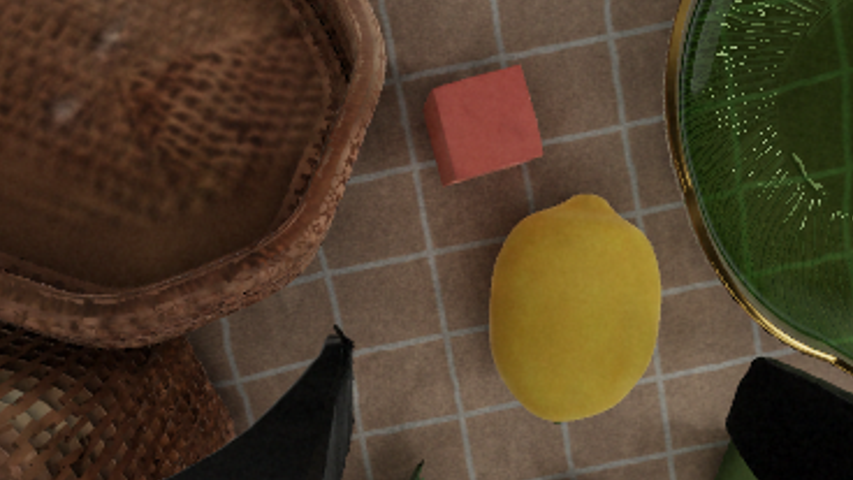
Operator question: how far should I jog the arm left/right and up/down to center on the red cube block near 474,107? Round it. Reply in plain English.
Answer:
I'd say 0 inches left and 2 inches up.
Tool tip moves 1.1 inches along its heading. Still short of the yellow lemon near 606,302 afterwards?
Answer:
yes
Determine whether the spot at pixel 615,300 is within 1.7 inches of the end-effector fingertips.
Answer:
no
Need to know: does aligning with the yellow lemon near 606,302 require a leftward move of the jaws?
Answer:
no
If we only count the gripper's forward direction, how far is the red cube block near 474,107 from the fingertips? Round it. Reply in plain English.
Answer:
It's 4 inches.
